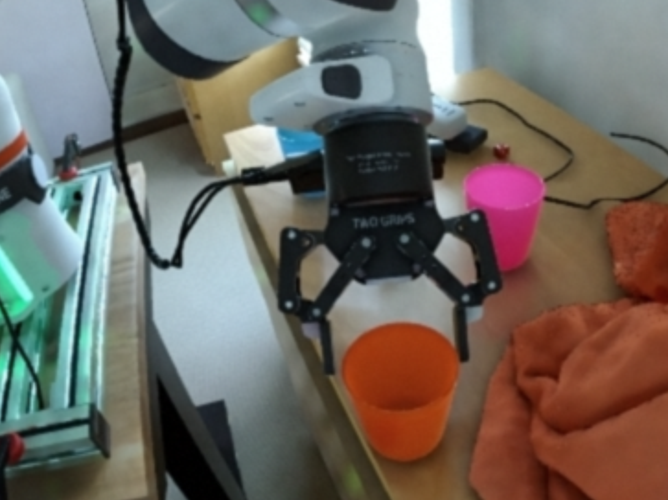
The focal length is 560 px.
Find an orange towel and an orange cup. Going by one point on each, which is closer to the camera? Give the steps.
Orange towel: at (643, 456), depth ≈ 28.7 cm
Orange cup: at (413, 414), depth ≈ 32.4 cm
Depths: 28.7 < 32.4
Answer: orange towel
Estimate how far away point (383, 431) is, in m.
0.344
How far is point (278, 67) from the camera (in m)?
2.125
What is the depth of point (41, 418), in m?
0.411
